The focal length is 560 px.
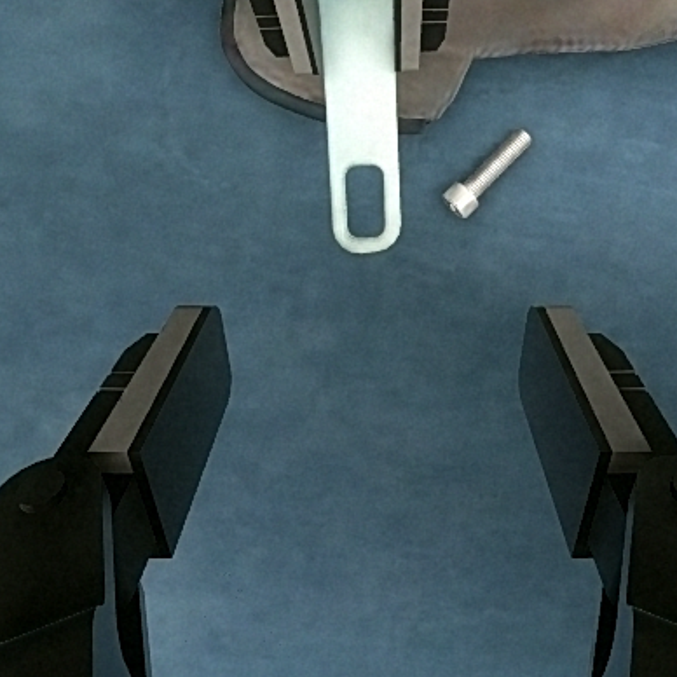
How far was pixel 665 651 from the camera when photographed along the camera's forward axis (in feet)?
0.152

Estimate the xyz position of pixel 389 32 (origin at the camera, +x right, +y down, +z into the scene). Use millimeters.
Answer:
(15, -89, 153)

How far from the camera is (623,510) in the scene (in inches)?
2.70

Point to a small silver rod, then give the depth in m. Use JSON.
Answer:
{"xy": [508, 152], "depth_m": 0.251}

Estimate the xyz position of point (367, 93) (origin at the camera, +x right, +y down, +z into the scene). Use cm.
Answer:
(0.9, -7.2, 15.7)

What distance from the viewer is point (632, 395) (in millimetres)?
84

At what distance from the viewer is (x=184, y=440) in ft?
0.300

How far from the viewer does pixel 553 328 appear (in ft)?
0.302

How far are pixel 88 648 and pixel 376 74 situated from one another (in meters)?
0.150

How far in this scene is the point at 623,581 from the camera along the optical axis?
59mm

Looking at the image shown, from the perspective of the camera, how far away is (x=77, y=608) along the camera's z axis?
0.193 feet

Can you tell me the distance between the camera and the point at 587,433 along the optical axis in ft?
0.246

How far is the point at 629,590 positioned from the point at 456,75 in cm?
23.7
